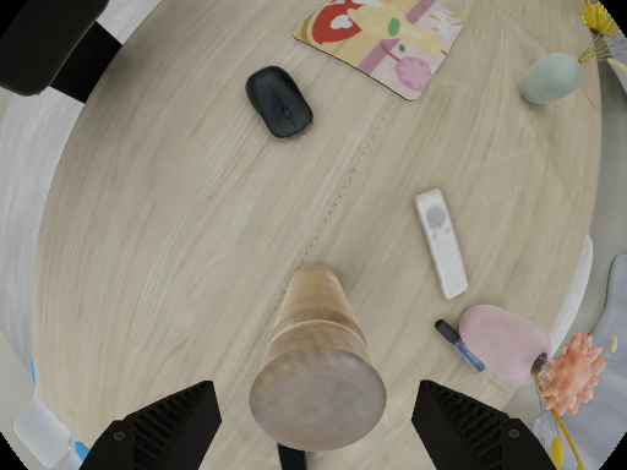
Q1. For the black computer mouse located at (274, 92) and the light brown cylindrical container located at (321, 284), which is farther from the camera? Use a full sentence.
A1. Out of the black computer mouse located at (274, 92) and the light brown cylindrical container located at (321, 284), the one further from the camera is the black computer mouse.

Q2. For the pale green vase located at (548, 77) and pixel (524, 136), which is farther from the camera? Use a full sentence.
A2. Out of the pale green vase located at (548, 77) and pixel (524, 136), the one further from the camera is pixel (524, 136).

Q3. For the white rectangular bar located at (448, 255) and the pink vase located at (491, 331), which is farther from the camera? Use a full sentence.
A3. Out of the white rectangular bar located at (448, 255) and the pink vase located at (491, 331), the one further from the camera is the white rectangular bar.

